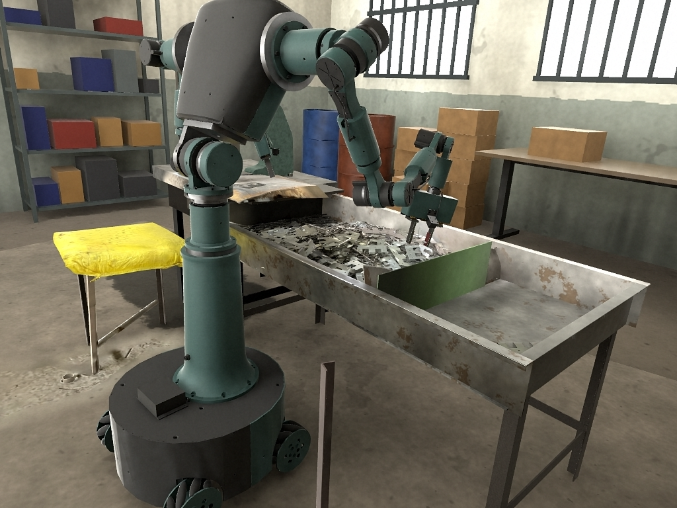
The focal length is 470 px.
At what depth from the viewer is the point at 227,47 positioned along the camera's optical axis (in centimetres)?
109.5

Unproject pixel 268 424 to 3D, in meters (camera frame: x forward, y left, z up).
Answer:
(1.301, 0.193, -0.468)

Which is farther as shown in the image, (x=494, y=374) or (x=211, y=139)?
(x=211, y=139)

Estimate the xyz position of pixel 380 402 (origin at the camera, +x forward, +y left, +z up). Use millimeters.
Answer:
(1793, -159, -561)

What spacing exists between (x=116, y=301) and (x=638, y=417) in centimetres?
243.5

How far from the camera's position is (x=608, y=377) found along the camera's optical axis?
2.033 metres

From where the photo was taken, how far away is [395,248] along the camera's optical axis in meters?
1.601

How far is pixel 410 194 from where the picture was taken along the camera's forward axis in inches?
44.09

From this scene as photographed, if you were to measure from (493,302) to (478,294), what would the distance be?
0.202ft

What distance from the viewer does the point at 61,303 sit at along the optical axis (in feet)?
8.032

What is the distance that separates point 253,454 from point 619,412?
1.404 meters

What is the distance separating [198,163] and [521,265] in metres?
1.026

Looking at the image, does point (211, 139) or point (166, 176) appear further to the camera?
point (166, 176)

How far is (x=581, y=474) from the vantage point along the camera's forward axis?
1.495 metres

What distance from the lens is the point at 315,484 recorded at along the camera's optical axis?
1407 millimetres

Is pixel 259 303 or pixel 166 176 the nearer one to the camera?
pixel 166 176

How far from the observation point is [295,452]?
4.637 ft
